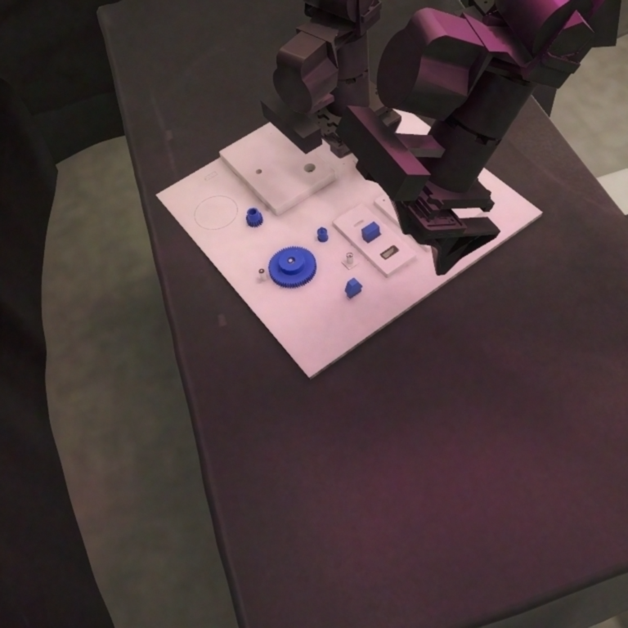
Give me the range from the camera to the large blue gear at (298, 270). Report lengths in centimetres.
About 84.1 centimeters.
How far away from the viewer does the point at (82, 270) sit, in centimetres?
Roughly 187.7 centimeters.
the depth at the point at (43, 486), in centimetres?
The depth is 138.4 centimeters.
